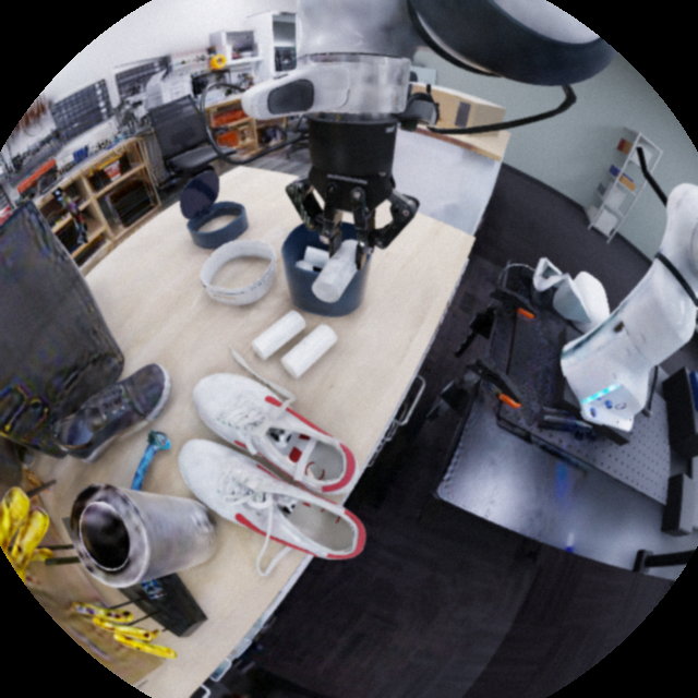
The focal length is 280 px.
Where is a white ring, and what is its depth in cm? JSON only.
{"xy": [244, 248], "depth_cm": 48.8}
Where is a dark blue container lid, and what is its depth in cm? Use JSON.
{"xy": [205, 189], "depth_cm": 48.5}
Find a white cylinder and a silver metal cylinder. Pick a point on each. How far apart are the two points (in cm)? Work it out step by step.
White cylinder: at (329, 276), depth ≈ 28.0 cm
Silver metal cylinder: at (196, 532), depth ≈ 20.7 cm
Gap across the image ≈ 29.5 cm
Depth gap = 28.0 − 20.7 = 7.3 cm
Straight-line distance = √(gap across the image² + depth gap²) = √(29.5² + 7.3²) = 30.4 cm
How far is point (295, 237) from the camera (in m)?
0.417
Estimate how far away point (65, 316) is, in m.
0.229
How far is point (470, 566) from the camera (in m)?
0.868
